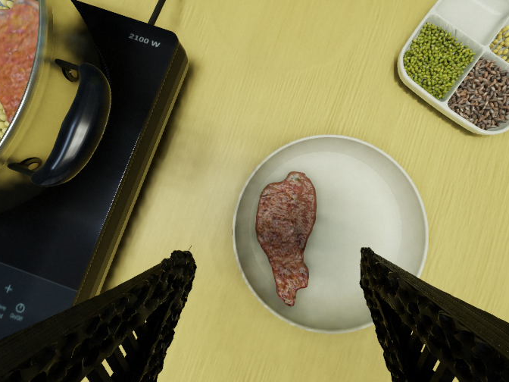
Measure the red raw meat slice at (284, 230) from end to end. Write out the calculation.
Real size ≈ 13.7 cm
Edge pixels: (277, 293), (291, 171)
Size in pixels = √((291 - 277)² + (293 - 171)²) = 123 px
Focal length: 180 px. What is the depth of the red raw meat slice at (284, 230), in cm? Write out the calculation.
Depth = focal length · real size / size in pixels = 180 · 13.7 / 123 = 20.0 cm
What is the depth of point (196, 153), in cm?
23.7
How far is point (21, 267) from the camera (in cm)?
17.8
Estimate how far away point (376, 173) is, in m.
0.226
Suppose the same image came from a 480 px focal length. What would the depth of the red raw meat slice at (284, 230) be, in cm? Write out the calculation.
Depth = focal length · real size / size in pixels = 480 · 13.7 / 123 = 53.5 cm
